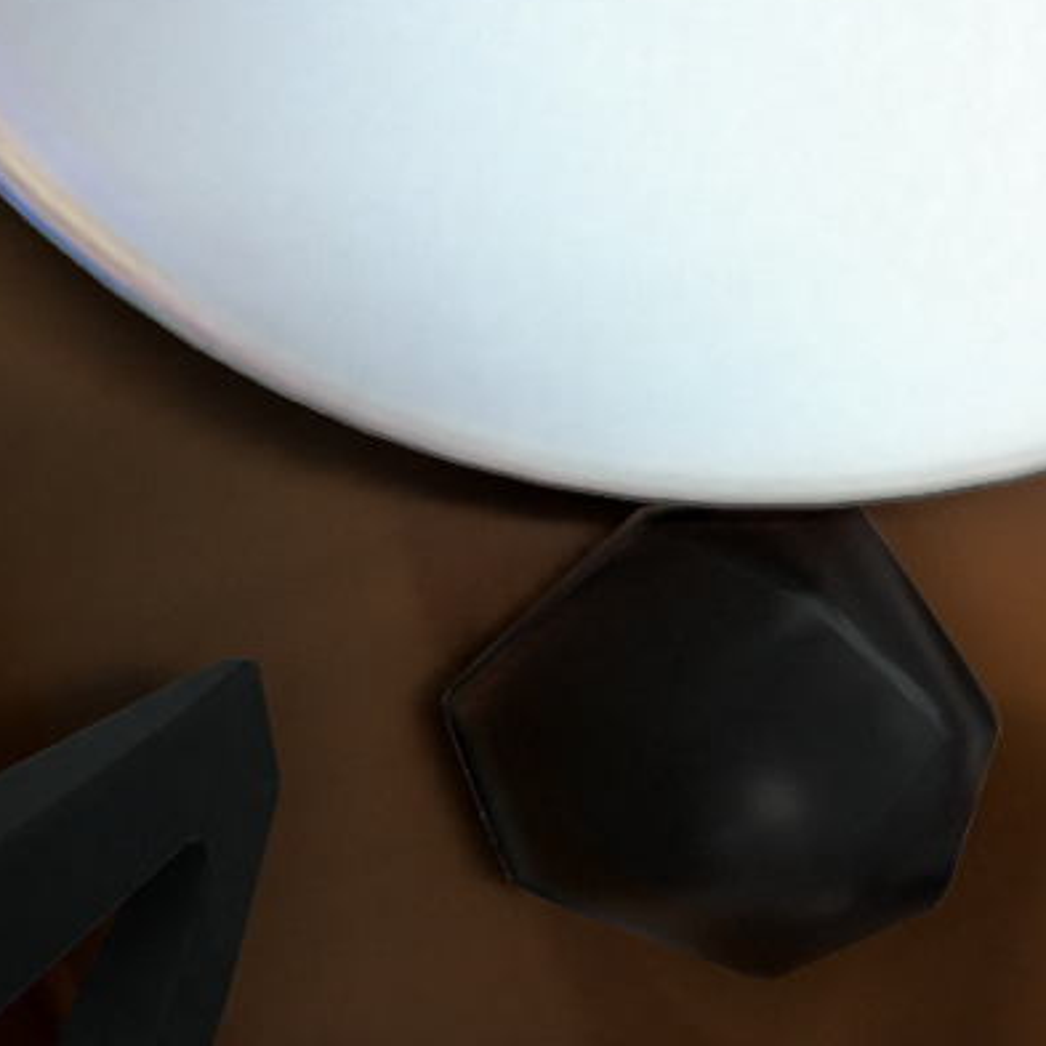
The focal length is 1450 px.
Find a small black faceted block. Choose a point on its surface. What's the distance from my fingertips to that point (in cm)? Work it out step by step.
Where the fingertips would meet: at (752, 738), depth ~ 11.8 cm
Small black faceted block: at (703, 791), depth ~ 13.0 cm
Forward = object depth - fingertip depth = 13.0 - 11.8 = 1.2 cm
Right of the fingertips ~ -0.4 cm
Down from the fingertips ~ 0.7 cm
Total distance = sqrt(forward**2 + right**2 + down**2) = sqrt(1.2**2 + (-0.4)**2 + 0.7**2) = 1.4 cm
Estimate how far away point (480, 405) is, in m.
0.114
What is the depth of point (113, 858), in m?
0.092
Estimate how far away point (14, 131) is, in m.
0.112
